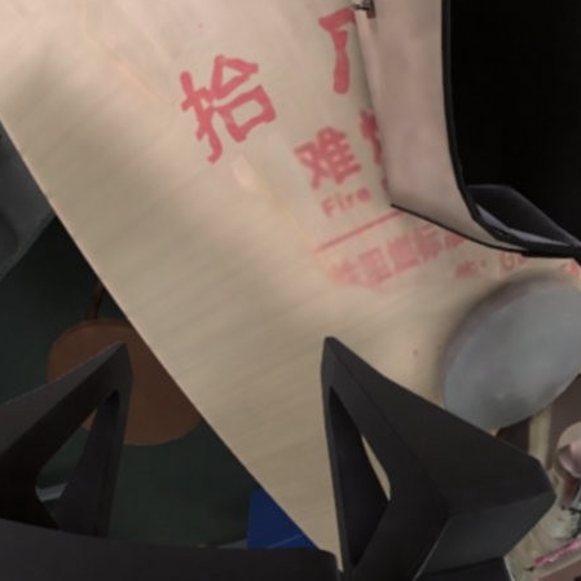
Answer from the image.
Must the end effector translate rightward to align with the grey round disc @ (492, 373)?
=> Yep.
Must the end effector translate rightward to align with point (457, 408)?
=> Yep.
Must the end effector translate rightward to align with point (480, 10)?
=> Yep.
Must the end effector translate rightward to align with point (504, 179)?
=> Yep.
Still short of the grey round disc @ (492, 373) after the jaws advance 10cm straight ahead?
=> Yep.
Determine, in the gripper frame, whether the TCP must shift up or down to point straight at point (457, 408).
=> Move down.
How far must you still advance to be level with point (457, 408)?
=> Point (457, 408) is 0.169m ahead.
